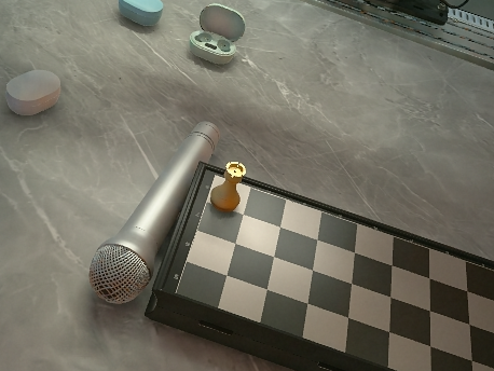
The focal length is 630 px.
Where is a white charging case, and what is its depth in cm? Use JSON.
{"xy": [36, 84], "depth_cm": 65.2}
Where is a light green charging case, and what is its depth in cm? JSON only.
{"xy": [218, 26], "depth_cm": 80.4}
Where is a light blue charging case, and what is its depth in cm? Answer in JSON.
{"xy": [149, 8], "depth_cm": 79.4}
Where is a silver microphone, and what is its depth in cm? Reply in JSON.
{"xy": [169, 200], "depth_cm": 56.9}
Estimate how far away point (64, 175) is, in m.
0.613
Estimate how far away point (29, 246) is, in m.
0.552
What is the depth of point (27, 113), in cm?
65.2
